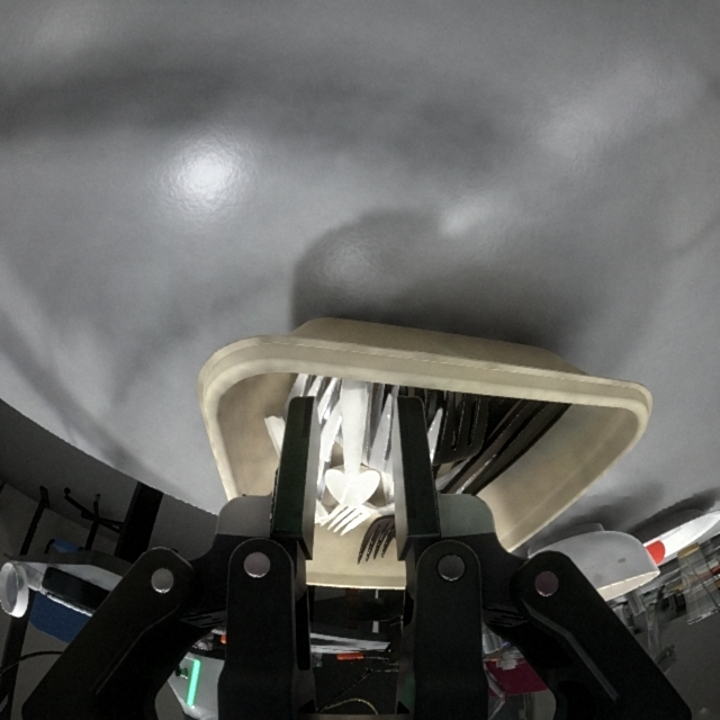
### Tell me the distance from the camera to the surface at (518, 516). Round it.
Roughly 17 cm

### How far back from the lens is the white plastic spoon at (350, 483)? Round it.
Roughly 21 cm

### Does the surface at (309, 327) fall at a range of less than 30 cm from the camera? (Y/N)
Y

